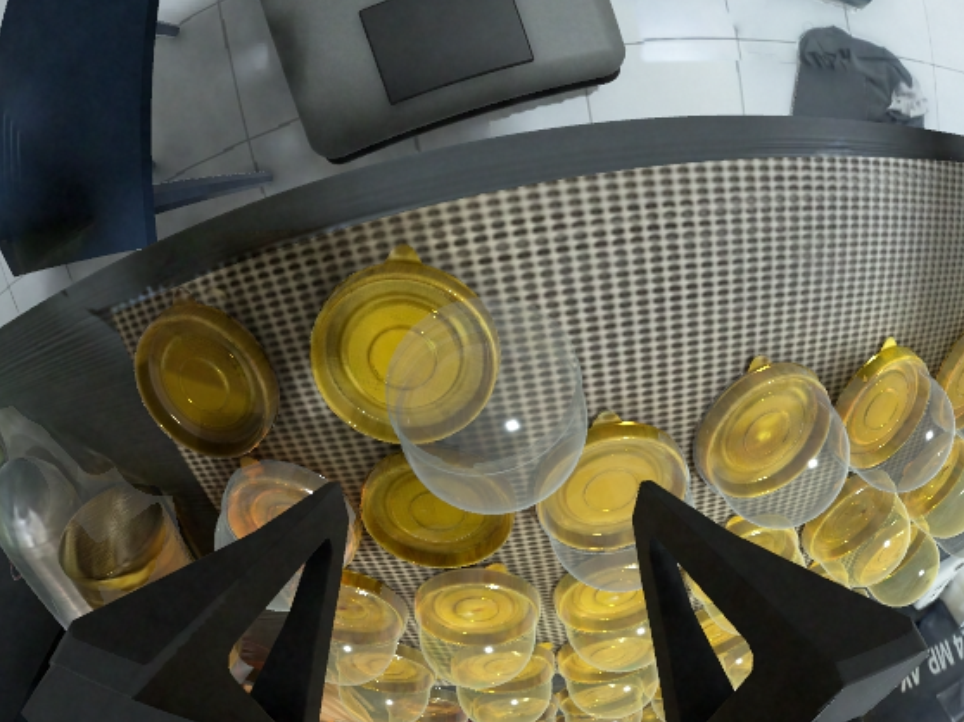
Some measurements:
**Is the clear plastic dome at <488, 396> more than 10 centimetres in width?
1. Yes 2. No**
2.

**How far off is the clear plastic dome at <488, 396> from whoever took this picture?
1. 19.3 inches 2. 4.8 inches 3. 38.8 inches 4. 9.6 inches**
2.

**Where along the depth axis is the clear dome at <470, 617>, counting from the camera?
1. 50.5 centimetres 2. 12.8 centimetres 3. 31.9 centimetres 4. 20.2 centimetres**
4.

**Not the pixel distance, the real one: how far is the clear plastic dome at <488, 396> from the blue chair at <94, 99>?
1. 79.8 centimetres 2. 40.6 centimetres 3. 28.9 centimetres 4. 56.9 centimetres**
4.

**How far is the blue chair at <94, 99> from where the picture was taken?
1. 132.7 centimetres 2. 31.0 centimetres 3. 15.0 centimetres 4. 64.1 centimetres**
2.

